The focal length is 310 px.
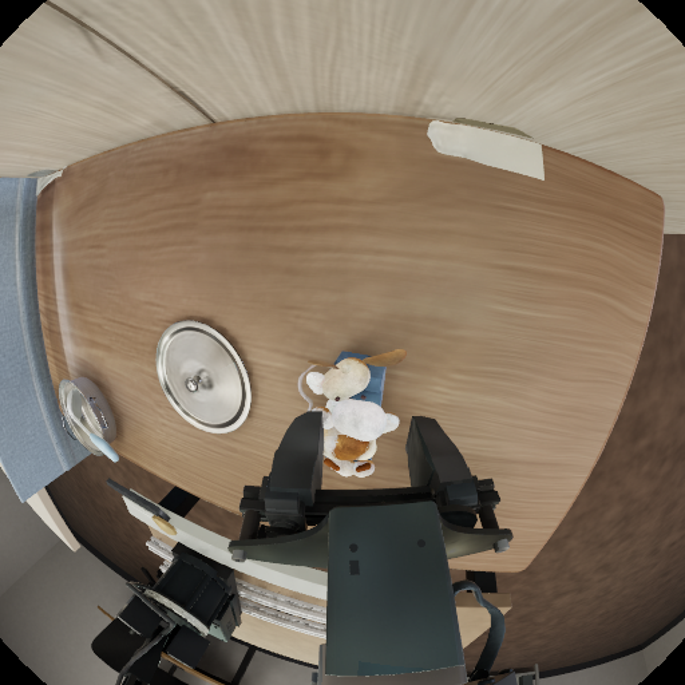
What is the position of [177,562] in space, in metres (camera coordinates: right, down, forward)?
(-0.207, 0.276, 0.284)

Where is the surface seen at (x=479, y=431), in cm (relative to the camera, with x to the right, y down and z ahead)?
(9.4, 6.1, 19.3)

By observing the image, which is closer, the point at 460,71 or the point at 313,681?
the point at 313,681

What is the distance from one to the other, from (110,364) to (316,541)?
30.3 cm

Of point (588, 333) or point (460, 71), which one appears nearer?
point (460, 71)

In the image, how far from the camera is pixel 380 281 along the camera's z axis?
0.592 feet

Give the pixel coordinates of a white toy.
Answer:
(356, 443)

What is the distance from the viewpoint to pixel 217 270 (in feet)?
0.666

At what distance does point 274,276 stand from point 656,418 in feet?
4.524

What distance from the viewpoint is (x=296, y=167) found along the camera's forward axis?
6.71 inches

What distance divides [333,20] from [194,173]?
159mm

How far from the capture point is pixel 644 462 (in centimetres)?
77.7

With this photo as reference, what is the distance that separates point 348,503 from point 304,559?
1.04 inches

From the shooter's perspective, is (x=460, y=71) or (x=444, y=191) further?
(x=444, y=191)

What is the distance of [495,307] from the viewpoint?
168mm

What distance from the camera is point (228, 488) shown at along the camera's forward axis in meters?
0.270

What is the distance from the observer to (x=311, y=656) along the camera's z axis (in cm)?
43.7

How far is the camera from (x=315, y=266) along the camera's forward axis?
187 millimetres

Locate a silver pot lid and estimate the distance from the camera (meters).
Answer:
[202,398], 0.233 meters
